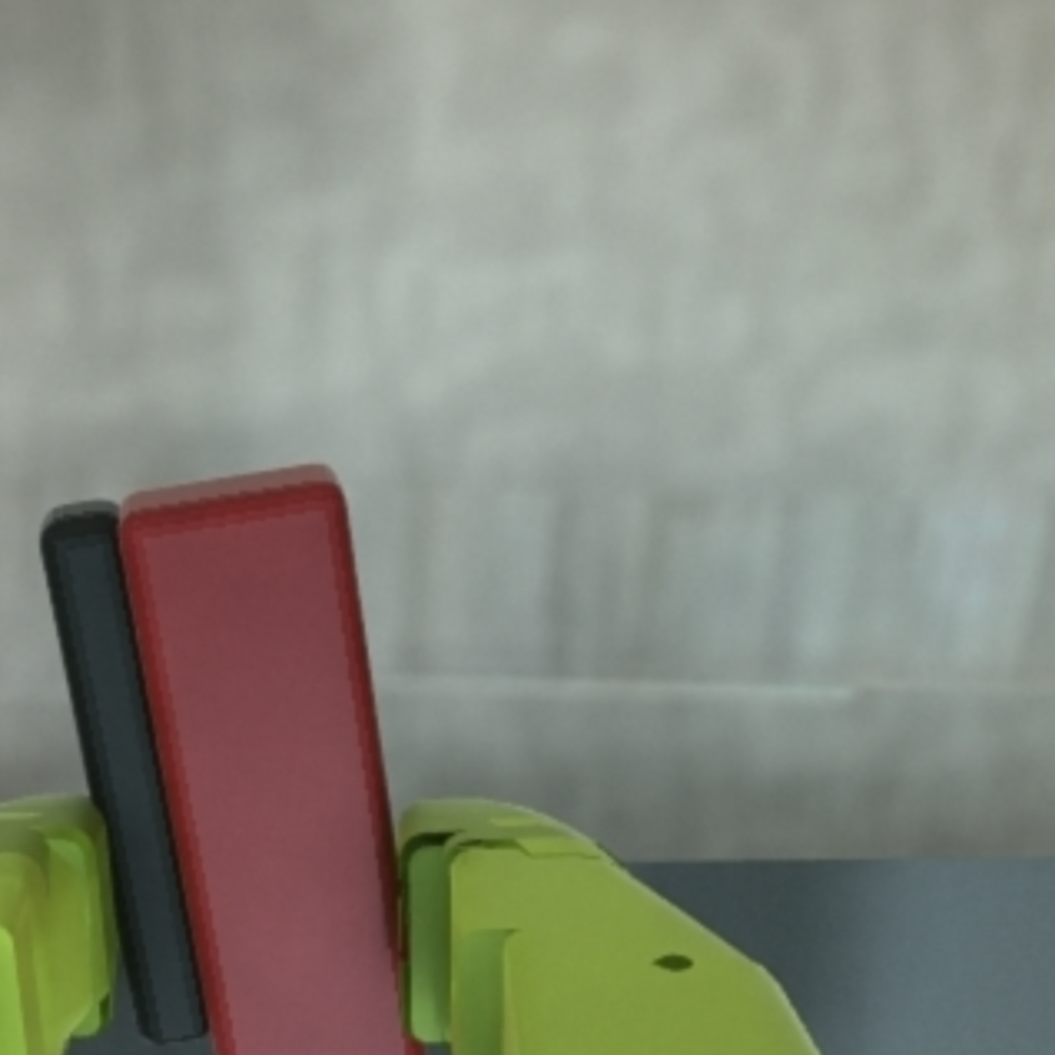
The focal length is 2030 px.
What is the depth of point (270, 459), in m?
0.153
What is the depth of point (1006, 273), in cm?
15.2
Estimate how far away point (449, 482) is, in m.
0.155
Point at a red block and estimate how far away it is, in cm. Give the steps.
Pixel: (280, 784)
Edge pixels: (103, 813), (384, 766)
Apparent size = sqrt((384 - 103)^2 + (813 - 766)^2) = 285 px
True size: about 1.5 cm
Distance = focal length * true size / apparent size = 2030 * 1.5 / 285 = 10.7 cm
